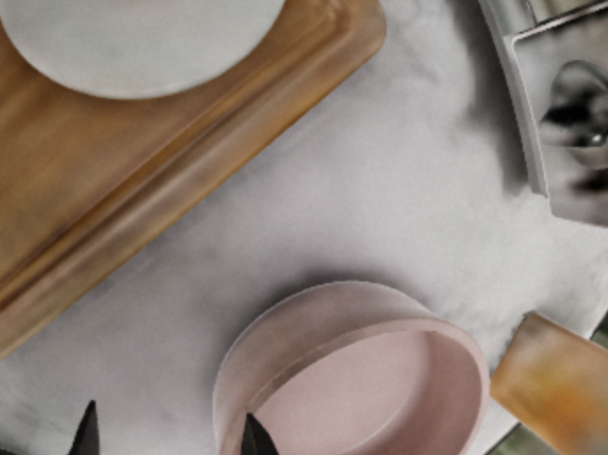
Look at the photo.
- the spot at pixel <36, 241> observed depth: 4.7 in
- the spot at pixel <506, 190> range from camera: 7.7 in
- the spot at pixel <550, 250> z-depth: 8.5 in
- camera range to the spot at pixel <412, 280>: 7.4 in
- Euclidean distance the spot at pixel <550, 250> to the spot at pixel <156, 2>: 9.7 in
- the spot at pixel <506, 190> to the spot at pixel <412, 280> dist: 2.8 in
